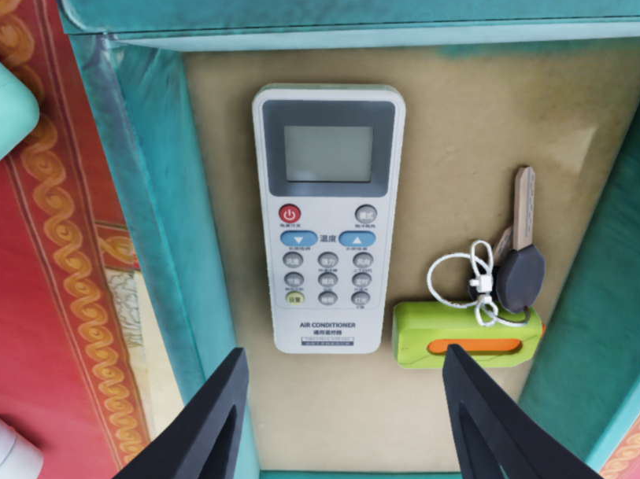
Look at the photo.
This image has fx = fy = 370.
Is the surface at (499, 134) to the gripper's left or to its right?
right
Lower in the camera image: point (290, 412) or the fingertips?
point (290, 412)
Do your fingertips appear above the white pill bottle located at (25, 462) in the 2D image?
yep
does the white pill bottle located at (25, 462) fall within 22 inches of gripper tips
yep
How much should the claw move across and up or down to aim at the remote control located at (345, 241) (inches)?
0.1 inches to the right and 0.4 inches up
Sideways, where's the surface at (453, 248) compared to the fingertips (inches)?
2.1 inches to the right
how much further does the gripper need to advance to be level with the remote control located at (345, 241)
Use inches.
roughly 2.0 inches
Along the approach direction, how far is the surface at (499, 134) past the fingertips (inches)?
roughly 2.6 inches
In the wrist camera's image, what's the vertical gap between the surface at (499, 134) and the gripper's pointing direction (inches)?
1.9 inches up
